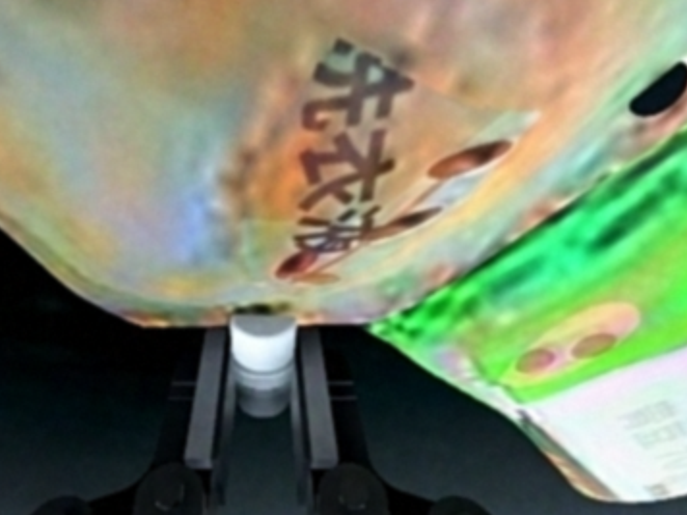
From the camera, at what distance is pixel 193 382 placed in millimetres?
89

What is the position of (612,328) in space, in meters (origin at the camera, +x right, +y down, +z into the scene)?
(0.066, 0.020, 0.121)

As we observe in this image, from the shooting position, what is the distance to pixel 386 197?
0.065 metres

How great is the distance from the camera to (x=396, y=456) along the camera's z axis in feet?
0.703

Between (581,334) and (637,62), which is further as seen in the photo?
(581,334)

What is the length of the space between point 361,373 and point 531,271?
7.6 cm

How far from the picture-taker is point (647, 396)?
144mm

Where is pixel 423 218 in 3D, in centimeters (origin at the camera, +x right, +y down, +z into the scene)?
(1.2, -0.6, 7.5)

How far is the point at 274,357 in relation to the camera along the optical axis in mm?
90

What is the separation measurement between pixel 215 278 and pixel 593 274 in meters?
0.094

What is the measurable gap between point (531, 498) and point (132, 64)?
0.308m

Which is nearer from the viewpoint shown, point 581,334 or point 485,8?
point 485,8

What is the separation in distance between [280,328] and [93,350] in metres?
0.096

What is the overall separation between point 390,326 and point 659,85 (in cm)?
8.2

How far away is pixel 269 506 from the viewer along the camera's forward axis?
9.41 inches

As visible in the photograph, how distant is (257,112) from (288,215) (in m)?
0.015

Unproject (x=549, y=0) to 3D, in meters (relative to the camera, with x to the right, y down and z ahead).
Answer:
(0.022, -0.029, 0.057)

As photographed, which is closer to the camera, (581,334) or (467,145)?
(467,145)

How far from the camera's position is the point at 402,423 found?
0.195 meters

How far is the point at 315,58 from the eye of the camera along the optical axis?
0.170 ft

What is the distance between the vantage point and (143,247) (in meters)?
0.066
